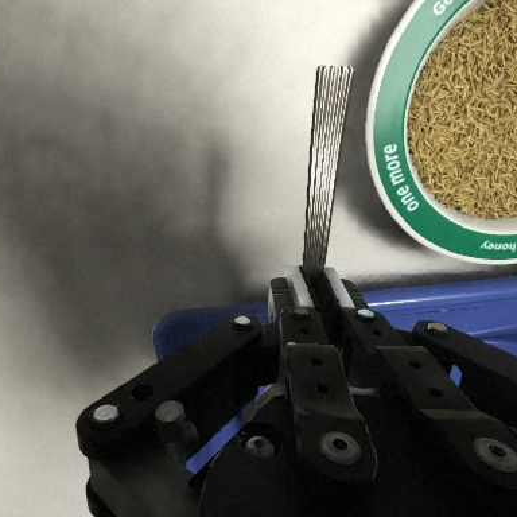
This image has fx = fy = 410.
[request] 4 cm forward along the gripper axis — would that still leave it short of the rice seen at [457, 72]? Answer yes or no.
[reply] Yes.
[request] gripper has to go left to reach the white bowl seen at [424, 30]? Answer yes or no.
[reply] No.
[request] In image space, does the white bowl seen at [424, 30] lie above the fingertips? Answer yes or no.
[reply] Yes.
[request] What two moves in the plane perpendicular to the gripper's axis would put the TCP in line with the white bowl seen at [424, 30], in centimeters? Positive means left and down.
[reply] -5.9, -10.2
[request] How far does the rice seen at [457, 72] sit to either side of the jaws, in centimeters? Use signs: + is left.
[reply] -8.4
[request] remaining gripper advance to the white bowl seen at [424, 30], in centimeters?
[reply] 7.2
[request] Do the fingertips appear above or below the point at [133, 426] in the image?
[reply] Above.
